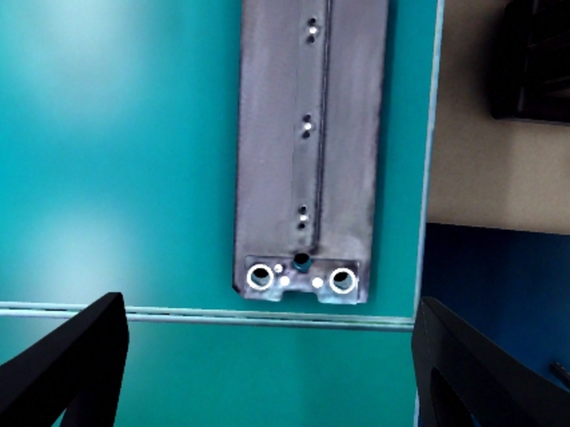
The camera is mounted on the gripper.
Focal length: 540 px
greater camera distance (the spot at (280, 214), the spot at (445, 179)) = spot at (445, 179)
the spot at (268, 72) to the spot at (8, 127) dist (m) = 0.105
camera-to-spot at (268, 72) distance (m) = 0.198
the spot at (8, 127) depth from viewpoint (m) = 0.212
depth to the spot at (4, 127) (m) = 0.212
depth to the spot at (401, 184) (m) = 0.216
